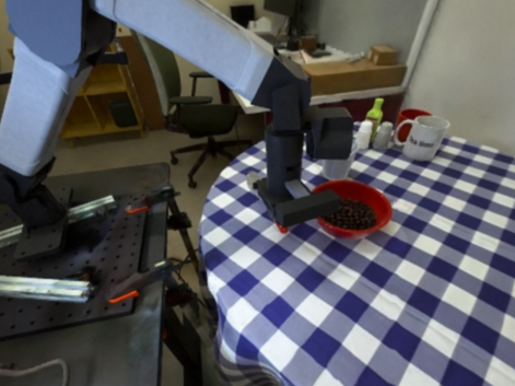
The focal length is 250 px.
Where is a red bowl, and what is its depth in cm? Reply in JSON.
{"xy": [366, 191], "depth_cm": 54.5}
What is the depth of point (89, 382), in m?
0.324
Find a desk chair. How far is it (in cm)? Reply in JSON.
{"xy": [195, 115], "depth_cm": 180.0}
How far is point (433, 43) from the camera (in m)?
1.019
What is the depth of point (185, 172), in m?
2.067
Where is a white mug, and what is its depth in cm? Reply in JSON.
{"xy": [432, 136], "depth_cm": 65.6}
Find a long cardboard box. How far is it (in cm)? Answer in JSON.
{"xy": [353, 72], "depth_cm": 109.0}
